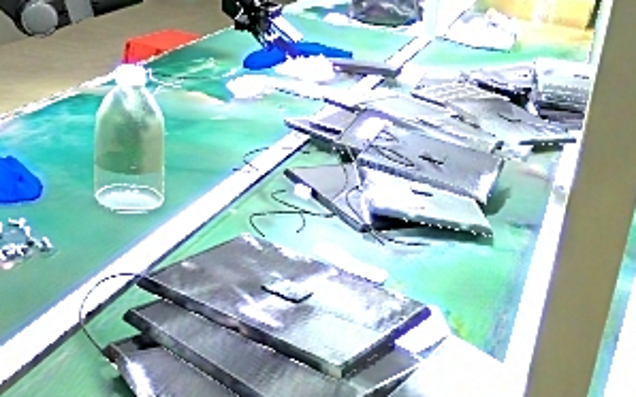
> the camera and the panel at <481, 173> more than 67 cm apart? Yes or no?
yes
> what is distance between the white bag at <477, 37> and the spot at <321, 156>
Give it in cm. Reply in plain English.
Measured point to point, the white bag at <477, 37> and the spot at <321, 156> are 113 cm apart.
> Compute the depth of the spot at <415, 84> in camera coordinates. Give it in cm. Reply in plain English.
The spot at <415, 84> appears at a camera distance of 204 cm.
